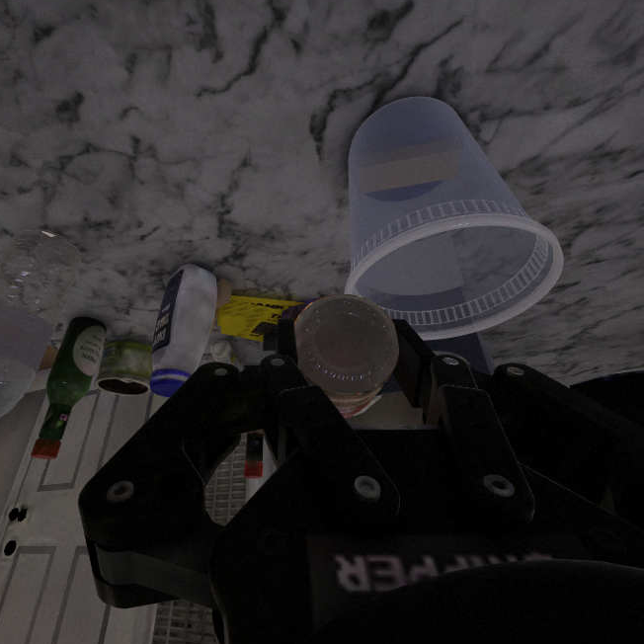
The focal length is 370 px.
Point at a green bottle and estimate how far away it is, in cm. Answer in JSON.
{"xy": [60, 387], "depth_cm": 45.1}
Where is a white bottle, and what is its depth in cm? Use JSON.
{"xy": [187, 290], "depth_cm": 38.0}
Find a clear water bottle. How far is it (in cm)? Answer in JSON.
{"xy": [46, 262], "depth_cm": 35.1}
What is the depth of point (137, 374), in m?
0.544
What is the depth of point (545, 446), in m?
0.116
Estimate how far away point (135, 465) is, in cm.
8.0
